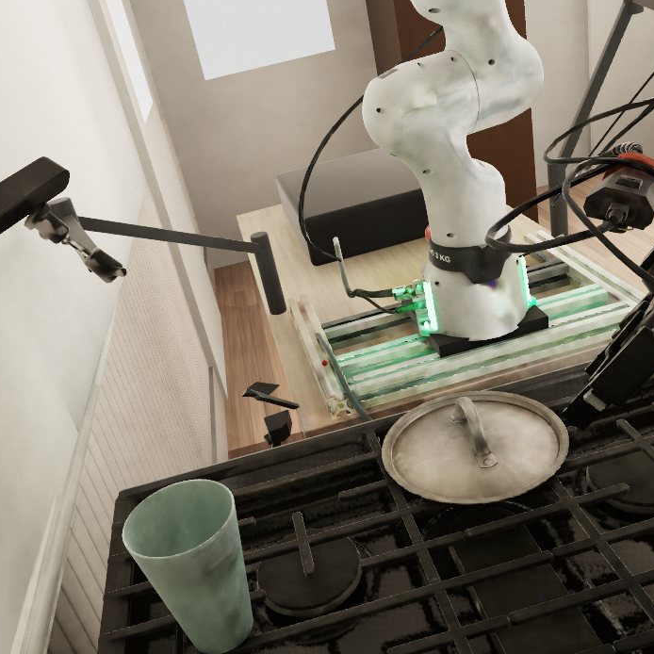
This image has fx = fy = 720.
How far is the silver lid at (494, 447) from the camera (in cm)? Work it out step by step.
True size ≈ 19.4 cm
Edge pixels: (382, 447), (568, 447)
Apparent size = 568 - 382 = 186 px
Distance from the camera = focal length * true size / apparent size = 720 * 19.4 / 186 = 75.1 cm
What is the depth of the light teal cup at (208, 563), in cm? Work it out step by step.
True size ≈ 14.1 cm
Edge pixels: (158, 490), (252, 626)
Apparent size = sqrt((252 - 158)^2 + (626 - 490)^2) = 165 px
Distance from the camera = focal length * true size / apparent size = 720 * 14.1 / 165 = 61.5 cm
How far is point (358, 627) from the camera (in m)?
0.673
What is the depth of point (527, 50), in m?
0.919
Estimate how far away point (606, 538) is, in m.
0.627
